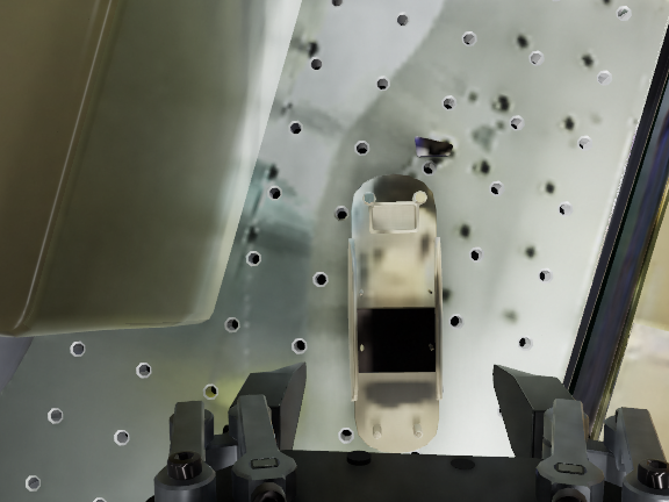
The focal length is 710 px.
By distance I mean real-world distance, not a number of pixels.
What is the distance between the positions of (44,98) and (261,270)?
0.13 metres

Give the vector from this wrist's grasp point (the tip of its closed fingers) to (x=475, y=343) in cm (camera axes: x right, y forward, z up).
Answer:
(2.8, 1.6, 0.7)

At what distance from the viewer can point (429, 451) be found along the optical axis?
0.811ft

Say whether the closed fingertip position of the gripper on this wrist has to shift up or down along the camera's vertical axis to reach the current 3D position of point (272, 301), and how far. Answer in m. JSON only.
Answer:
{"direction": "up", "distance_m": 0.021}

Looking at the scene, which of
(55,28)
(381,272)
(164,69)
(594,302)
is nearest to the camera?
(55,28)

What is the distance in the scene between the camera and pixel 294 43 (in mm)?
260

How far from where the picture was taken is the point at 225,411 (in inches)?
9.94

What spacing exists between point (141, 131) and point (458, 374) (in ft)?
0.47

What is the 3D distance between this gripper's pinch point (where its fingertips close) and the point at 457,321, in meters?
0.04

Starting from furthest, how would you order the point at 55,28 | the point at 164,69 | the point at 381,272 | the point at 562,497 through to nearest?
the point at 381,272
the point at 164,69
the point at 55,28
the point at 562,497

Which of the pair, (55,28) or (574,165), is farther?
(574,165)

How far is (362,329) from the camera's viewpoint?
0.762 ft

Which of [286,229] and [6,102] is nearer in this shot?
[6,102]

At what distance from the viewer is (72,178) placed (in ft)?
0.44

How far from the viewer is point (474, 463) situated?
0.14 metres

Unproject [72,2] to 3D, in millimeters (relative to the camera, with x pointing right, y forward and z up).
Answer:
(-48, 133, 46)

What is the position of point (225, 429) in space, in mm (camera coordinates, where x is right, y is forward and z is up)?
(-27, 179, -45)

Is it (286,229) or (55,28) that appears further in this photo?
(286,229)

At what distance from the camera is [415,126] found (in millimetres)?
255

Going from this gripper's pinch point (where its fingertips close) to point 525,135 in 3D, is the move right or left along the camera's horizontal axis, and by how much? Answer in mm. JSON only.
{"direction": "right", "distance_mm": 47}

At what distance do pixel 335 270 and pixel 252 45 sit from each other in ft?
0.27

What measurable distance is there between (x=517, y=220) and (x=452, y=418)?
0.241 feet

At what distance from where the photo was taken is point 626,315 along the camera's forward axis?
0.927ft

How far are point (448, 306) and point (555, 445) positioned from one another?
0.12 m

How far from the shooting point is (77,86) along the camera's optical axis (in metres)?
0.13

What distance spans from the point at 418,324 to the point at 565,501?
121mm

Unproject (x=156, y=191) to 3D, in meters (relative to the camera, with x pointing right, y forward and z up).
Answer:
(-0.043, 0.173, 0.014)
